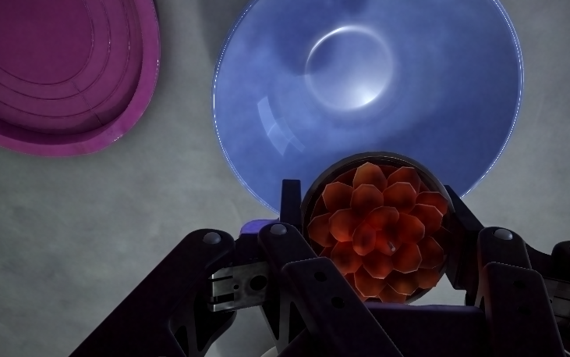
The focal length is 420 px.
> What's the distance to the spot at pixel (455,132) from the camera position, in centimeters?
24.7 centimeters
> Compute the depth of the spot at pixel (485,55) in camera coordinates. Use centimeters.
21.5 centimeters
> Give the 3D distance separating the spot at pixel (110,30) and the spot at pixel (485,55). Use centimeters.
21.9 centimeters
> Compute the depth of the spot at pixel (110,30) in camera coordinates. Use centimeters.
26.2 centimeters
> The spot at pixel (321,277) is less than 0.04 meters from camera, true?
no
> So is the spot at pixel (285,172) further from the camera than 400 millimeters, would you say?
no
